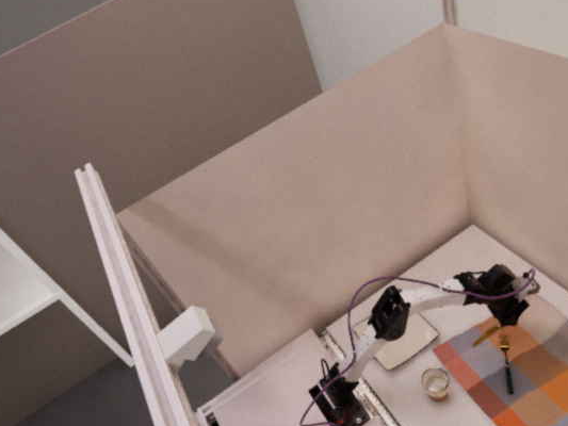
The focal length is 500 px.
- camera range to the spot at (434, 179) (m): 1.74
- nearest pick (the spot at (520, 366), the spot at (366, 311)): spot at (520, 366)
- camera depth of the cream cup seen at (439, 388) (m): 1.53
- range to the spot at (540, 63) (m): 1.19
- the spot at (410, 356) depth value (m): 1.62
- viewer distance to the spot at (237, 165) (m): 1.34
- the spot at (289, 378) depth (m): 1.72
